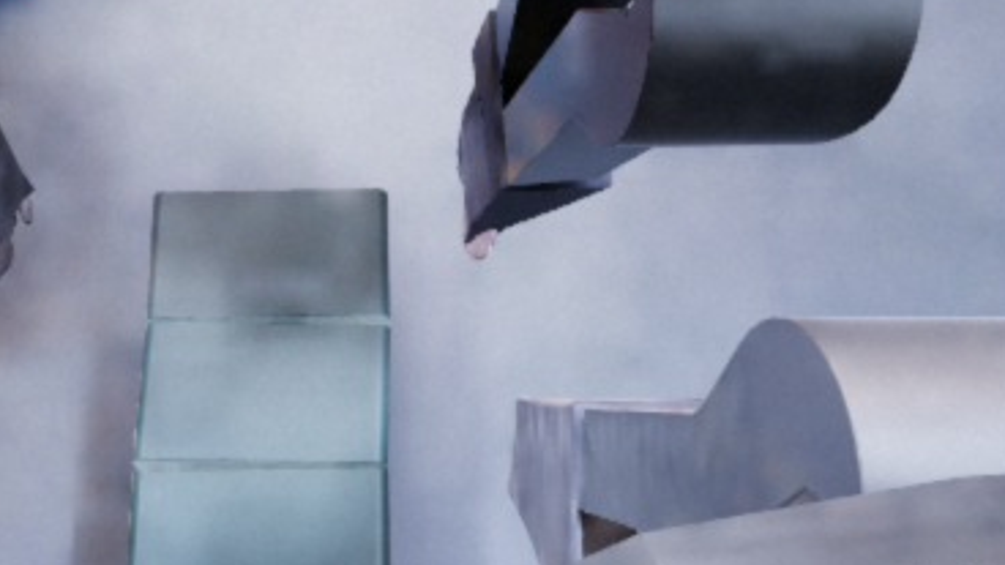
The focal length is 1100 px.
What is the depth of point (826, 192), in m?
0.212
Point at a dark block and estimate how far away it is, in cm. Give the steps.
Position in the image: (348, 263)
Edges: (150, 252), (390, 258)
Size in pixels = sqrt((390 - 150)**2 + (258 - 252)**2) = 240 px
True size ~ 3.7 cm
Depth = focal length * true size / size in pixels = 1100 * 3.7 / 240 = 17.0 cm
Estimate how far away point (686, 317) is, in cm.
20.3
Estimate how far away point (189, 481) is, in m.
0.155
